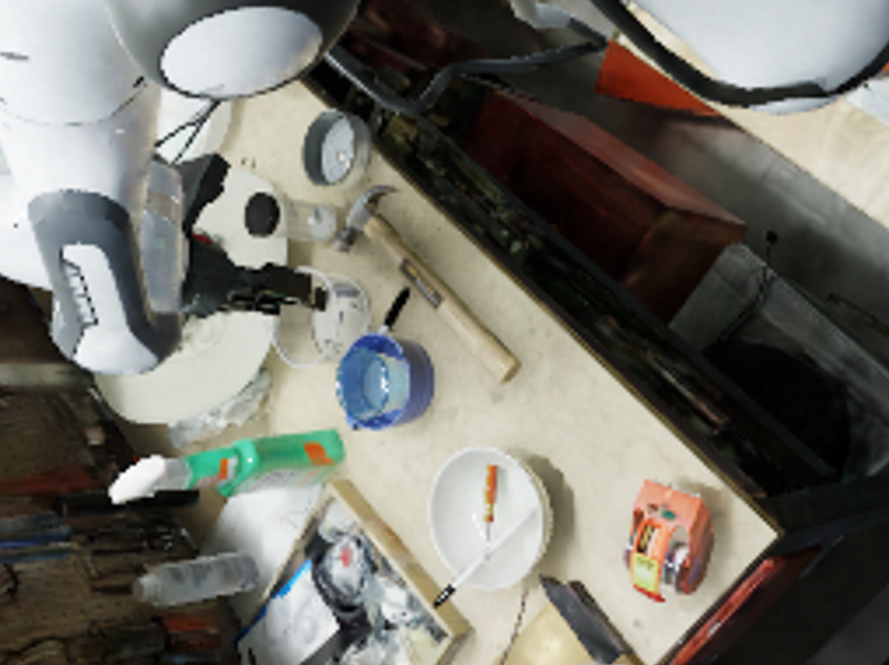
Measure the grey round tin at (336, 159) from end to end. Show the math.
Actual size: about 9.1 cm
Edges: (336, 108), (336, 189)
Size in the image = 189 - 108 = 81 px
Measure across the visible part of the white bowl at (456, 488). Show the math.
Actual size: about 13.7 cm
Edges: (439, 469), (535, 565)
Size in the image = sqrt((535 - 439)^2 + (565 - 469)^2) = 136 px
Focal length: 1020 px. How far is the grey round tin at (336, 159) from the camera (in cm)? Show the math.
Depth = focal length * actual size / size in the image = 1020 * 9.1 / 81 = 114.6 cm
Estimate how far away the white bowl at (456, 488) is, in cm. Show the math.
Depth = focal length * actual size / size in the image = 1020 * 13.7 / 136 = 102.8 cm
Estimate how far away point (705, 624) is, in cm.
95.1
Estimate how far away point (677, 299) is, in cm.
162.4
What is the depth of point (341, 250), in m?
1.178
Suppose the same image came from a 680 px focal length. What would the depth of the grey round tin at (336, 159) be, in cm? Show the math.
Depth = focal length * actual size / size in the image = 680 * 9.1 / 81 = 76.4 cm
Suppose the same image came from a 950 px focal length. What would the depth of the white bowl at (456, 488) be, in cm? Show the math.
Depth = focal length * actual size / size in the image = 950 * 13.7 / 136 = 95.7 cm
